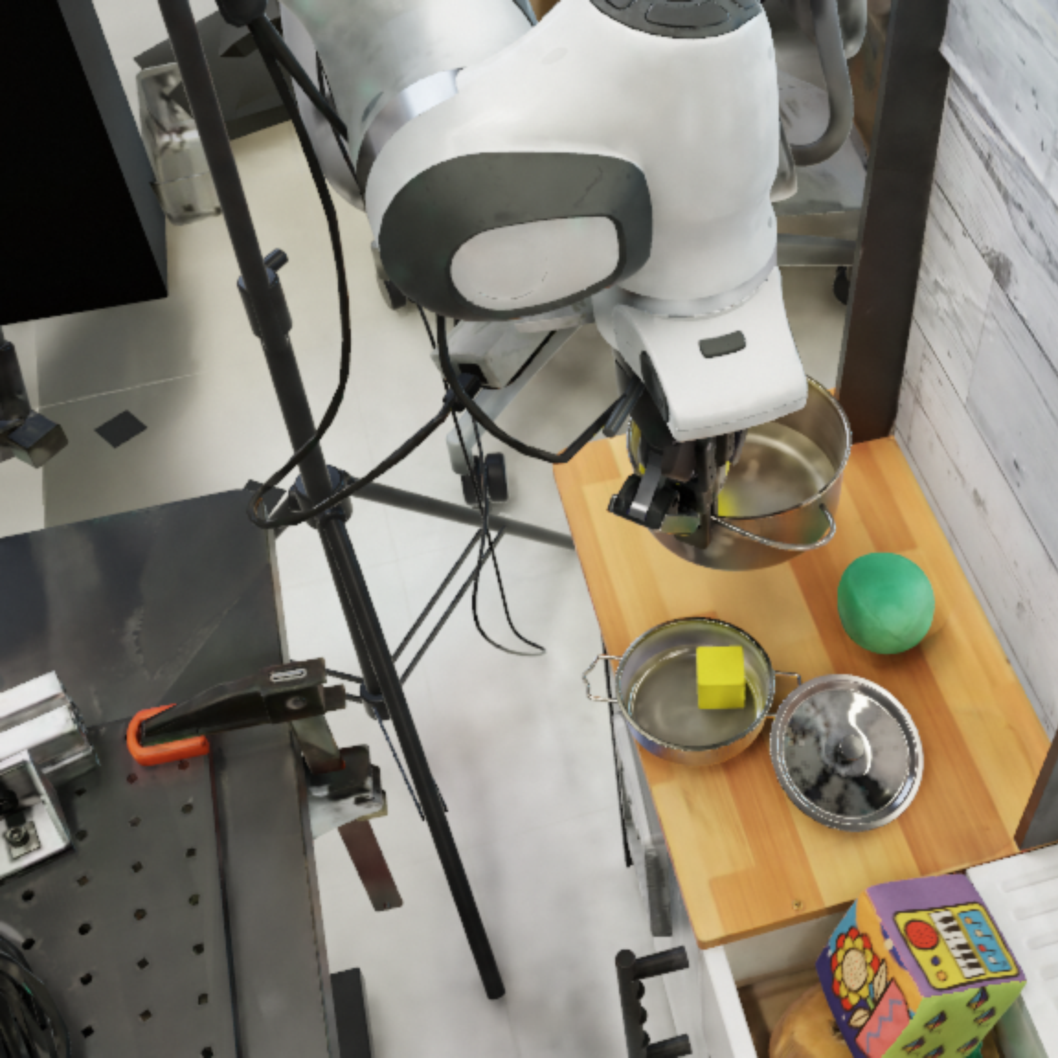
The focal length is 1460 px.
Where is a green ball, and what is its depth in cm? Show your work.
Location: (893, 605)
Edges: (886, 553), (886, 653)
Size in the image = 653 - 553 = 100 px
Real size ~ 6.4 cm
Distance from the camera = focal length * real size / size in the image = 1460 * 6.4 / 100 = 93.4 cm
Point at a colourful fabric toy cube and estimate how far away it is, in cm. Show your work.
Location: (924, 996)
Edges: (832, 1014), (1000, 930)
Size in the image = sqrt((1000 - 832)**2 + (1014 - 930)**2) = 188 px
Real size ~ 10.7 cm
Distance from the camera = focal length * real size / size in the image = 1460 * 10.7 / 188 = 83.1 cm
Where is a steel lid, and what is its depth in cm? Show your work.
Location: (836, 759)
Edges: (846, 674), (846, 832)
Size in the image = 832 - 674 = 158 px
Real size ~ 9.8 cm
Distance from the camera = focal length * real size / size in the image = 1460 * 9.8 / 158 = 90.6 cm
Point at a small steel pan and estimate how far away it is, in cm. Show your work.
Location: (671, 697)
Edges: (639, 637), (753, 740)
Size in the image = sqrt((753 - 639)**2 + (740 - 637)**2) = 154 px
Real size ~ 9.8 cm
Distance from the camera = focal length * real size / size in the image = 1460 * 9.8 / 154 = 92.9 cm
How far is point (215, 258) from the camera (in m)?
2.10
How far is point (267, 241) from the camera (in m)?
2.12
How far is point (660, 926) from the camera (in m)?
1.10
